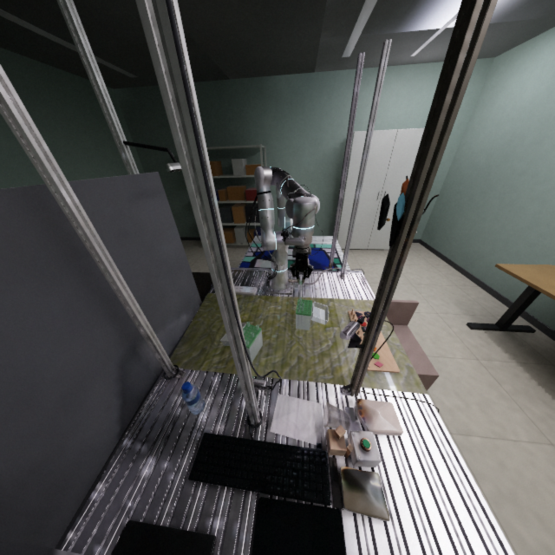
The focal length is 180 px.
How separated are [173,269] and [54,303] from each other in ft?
1.72

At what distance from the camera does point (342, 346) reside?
38.86 inches

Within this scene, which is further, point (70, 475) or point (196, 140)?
point (70, 475)

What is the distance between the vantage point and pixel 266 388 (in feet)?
2.12

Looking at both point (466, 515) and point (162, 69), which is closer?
point (162, 69)

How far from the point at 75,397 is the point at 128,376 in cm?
18.4

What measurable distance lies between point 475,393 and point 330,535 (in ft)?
5.68

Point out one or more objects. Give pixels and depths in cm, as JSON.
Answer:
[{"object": "white paper sheet", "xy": [297, 424], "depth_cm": 70.4}, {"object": "pipette tip box", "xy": [320, 310], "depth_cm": 111.9}, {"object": "grey button box", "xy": [364, 447], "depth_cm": 58.2}, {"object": "black keyboard", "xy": [219, 453], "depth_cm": 62.5}]

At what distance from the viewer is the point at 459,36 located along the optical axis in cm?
27.7

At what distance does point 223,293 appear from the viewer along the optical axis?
36.3 cm

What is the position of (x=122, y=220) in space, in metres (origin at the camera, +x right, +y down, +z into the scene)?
(-0.576, -0.211, 0.685)

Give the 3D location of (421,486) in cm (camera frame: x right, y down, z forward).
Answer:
(44.1, 64.1, 56.6)

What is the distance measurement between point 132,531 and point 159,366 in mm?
490

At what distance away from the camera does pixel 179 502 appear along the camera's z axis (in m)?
0.55

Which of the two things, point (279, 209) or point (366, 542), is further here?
point (279, 209)

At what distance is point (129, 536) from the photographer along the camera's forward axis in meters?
0.50

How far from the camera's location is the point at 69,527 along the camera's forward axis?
1.692 ft

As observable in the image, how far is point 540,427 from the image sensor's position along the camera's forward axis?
1.27 m
